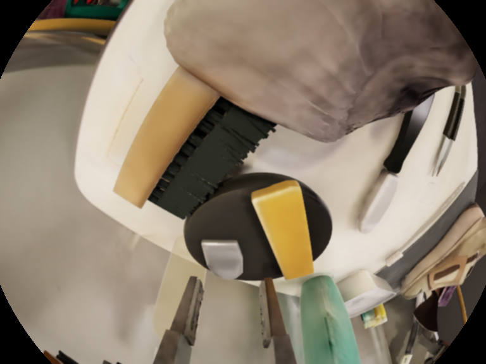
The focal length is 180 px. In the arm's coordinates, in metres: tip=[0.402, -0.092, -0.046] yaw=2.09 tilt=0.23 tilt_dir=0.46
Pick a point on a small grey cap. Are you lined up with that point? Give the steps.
Small grey cap: at (224, 266)
Spot straight below the gripper: (232, 262)
Gap right in the picture ≈ -0.005 m
Gap up in the picture ≈ -0.007 m
Picture right, in the arm's axes = (cos(yaw), sin(yaw)) = (cos(2.09), sin(2.09)) = (-0.496, 0.868)
Picture up, in the arm's axes = (-sin(yaw), cos(yaw)) = (-0.868, -0.496)
Move = gap right × picture right + gap up × picture up = -0.005 × (-0.496, 0.868) + (-0.007) × (-0.868, -0.496) = (0.009, -0.001) m
New position = tip + move = (0.402, -0.092) + (0.009, -0.001) = (0.411, -0.093) m
Distance to move = √(0.009² + (-0.001)²) = 0.009 m
Lined up (within 0.02 m)? 0.009 < 0.02, so yes
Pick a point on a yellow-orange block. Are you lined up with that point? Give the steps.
Yellow-orange block: at (296, 253)
Spot straight below the gripper: (232, 262)
Gap right in the picture ≈ 0.040 m
Gap up in the picture ≈ 0.014 m
Picture right, in the arm's axes = (cos(yaw), sin(yaw)) = (cos(2.09), sin(2.09)) = (-0.496, 0.868)
Picture up, in the arm's axes = (-sin(yaw), cos(yaw)) = (-0.868, -0.496)
Move = gap right × picture right + gap up × picture up = 0.040 × (-0.496, 0.868) + 0.014 × (-0.868, -0.496) = (-0.032, 0.028) m
New position = tip + move = (0.402, -0.092) + (-0.032, 0.028) = (0.370, -0.064) m
Distance to move = √((-0.032)² + 0.028²) = 0.043 m
Lined up (within 0.02 m)? 0.043 ≥ 0.02, so no
